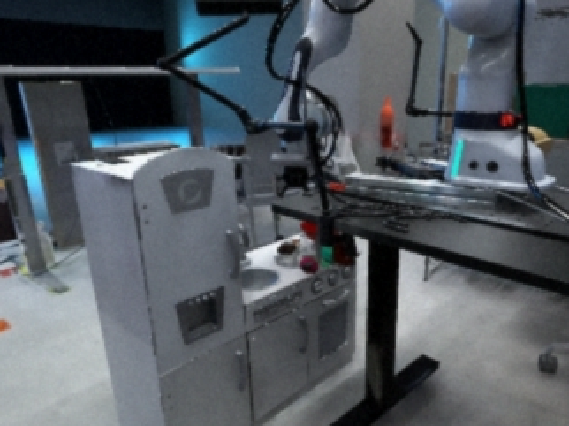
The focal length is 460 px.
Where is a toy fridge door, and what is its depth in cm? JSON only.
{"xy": [195, 425], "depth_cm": 117.6}
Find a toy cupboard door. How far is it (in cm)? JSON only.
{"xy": [273, 368], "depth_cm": 136.3}
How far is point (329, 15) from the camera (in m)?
1.096
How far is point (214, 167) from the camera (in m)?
1.053
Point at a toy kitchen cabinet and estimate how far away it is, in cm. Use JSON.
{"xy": [338, 310], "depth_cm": 156.6}
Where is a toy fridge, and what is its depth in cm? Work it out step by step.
Pixel: (181, 186)
Edge pixels: (143, 265), (240, 252)
Size in pixels = sqrt((240 - 143)^2 + (265 - 252)^2) = 98 px
Real size ≈ 22.8 cm
Depth = focal length * real size / size in pixels = 460 * 22.8 / 98 = 107.0 cm
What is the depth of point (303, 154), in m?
1.297
